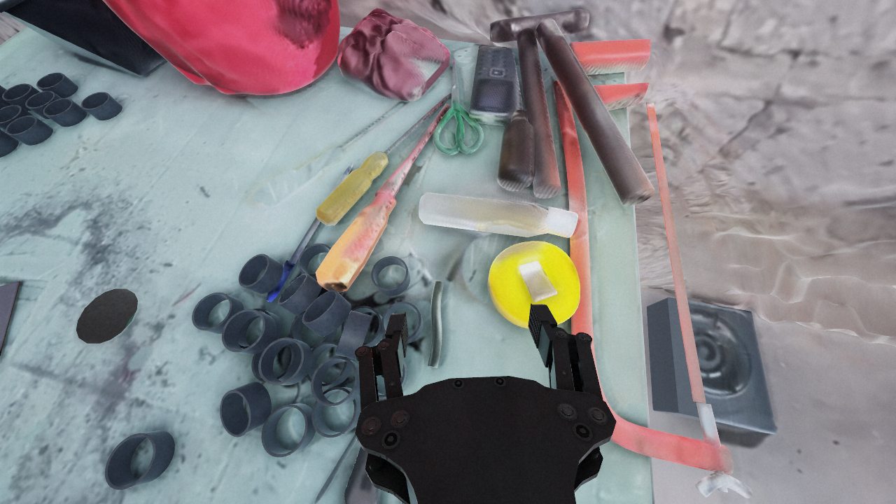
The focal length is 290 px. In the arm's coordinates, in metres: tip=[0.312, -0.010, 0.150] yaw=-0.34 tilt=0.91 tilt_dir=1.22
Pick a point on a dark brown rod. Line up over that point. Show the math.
Dark brown rod: pixel (559, 53)
Where the gripper would land: (464, 334)
Gap right in the picture ≈ 0.118 m
Gap up in the picture ≈ 0.270 m
Picture right, in the arm's axes = (cos(yaw), sin(yaw)) = (cos(-0.34), sin(-0.34)) = (0.943, -0.333)
Picture up, in the arm's axes = (-sin(yaw), cos(yaw)) = (0.333, 0.943)
Move = gap right × picture right + gap up × picture up = 0.118 × (0.943, -0.333) + 0.270 × (0.333, 0.943) = (0.201, 0.215) m
Goal = tip + move = (0.312, -0.010) + (0.201, 0.215) = (0.513, 0.205) m
Distance to move = √(0.201² + 0.215²) = 0.294 m
Lined up to begin with (within 0.02 m)? 0.294 ≥ 0.02, so no
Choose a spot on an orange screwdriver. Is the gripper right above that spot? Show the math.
Orange screwdriver: pixel (344, 274)
Where the gripper would land: (464, 334)
Gap right in the picture ≈ -0.086 m
Gap up in the picture ≈ 0.042 m
Picture right, in the arm's axes = (cos(yaw), sin(yaw)) = (cos(-0.34), sin(-0.34)) = (0.943, -0.333)
Picture up, in the arm's axes = (-sin(yaw), cos(yaw)) = (0.333, 0.943)
Move = gap right × picture right + gap up × picture up = -0.086 × (0.943, -0.333) + 0.042 × (0.333, 0.943) = (-0.067, 0.068) m
Goal = tip + move = (0.312, -0.010) + (-0.067, 0.068) = (0.245, 0.058) m
Distance to move = √((-0.067)² + 0.068²) = 0.095 m
Lined up (within 0.02 m)? 0.095 ≥ 0.02, so no
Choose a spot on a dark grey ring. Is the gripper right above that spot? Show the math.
Dark grey ring: pixel (394, 290)
Where the gripper would land: (464, 334)
Gap right in the picture ≈ -0.054 m
Gap up in the picture ≈ 0.035 m
Picture right, in the arm's axes = (cos(yaw), sin(yaw)) = (cos(-0.34), sin(-0.34)) = (0.943, -0.333)
Picture up, in the arm's axes = (-sin(yaw), cos(yaw)) = (0.333, 0.943)
Move = gap right × picture right + gap up × picture up = -0.054 × (0.943, -0.333) + 0.035 × (0.333, 0.943) = (-0.039, 0.051) m
Goal = tip + move = (0.312, -0.010) + (-0.039, 0.051) = (0.273, 0.041) m
Distance to move = √((-0.039)² + 0.051²) = 0.064 m
Lined up (within 0.02 m)? 0.064 ≥ 0.02, so no
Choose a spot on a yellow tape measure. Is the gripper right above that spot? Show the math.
Yellow tape measure: pixel (510, 295)
Where the gripper would land: (464, 334)
Gap right in the picture ≈ 0.033 m
Gap up in the picture ≈ 0.020 m
Picture right, in the arm's axes = (cos(yaw), sin(yaw)) = (cos(-0.34), sin(-0.34)) = (0.943, -0.333)
Picture up, in the arm's axes = (-sin(yaw), cos(yaw)) = (0.333, 0.943)
Move = gap right × picture right + gap up × picture up = 0.033 × (0.943, -0.333) + 0.020 × (0.333, 0.943) = (0.038, 0.008) m
Goal = tip + move = (0.312, -0.010) + (0.038, 0.008) = (0.350, -0.002) m
Distance to move = √(0.038² + 0.008²) = 0.039 m
Lined up (within 0.02 m)? 0.039 ≥ 0.02, so no
